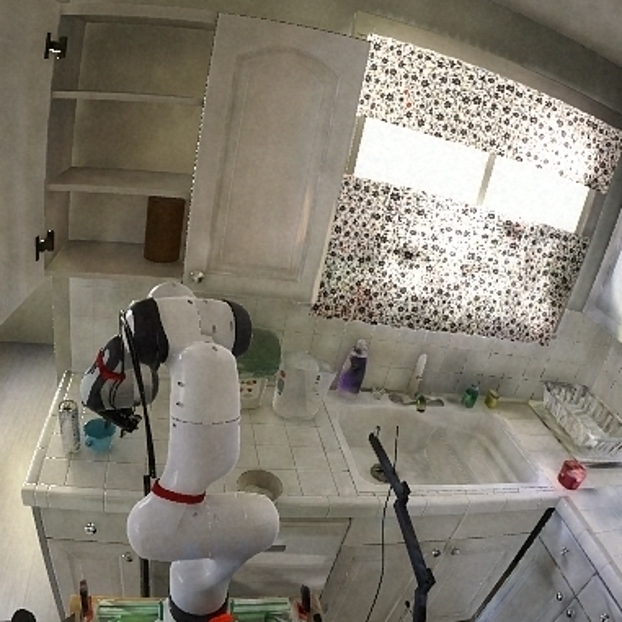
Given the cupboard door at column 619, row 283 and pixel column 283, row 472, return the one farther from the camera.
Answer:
the cupboard door at column 619, row 283
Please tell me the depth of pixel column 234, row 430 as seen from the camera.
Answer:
approx. 0.74 meters
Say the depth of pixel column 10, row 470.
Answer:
approx. 2.27 meters
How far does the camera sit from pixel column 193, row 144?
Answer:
approx. 1.47 meters
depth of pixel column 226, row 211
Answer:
approx. 1.27 meters
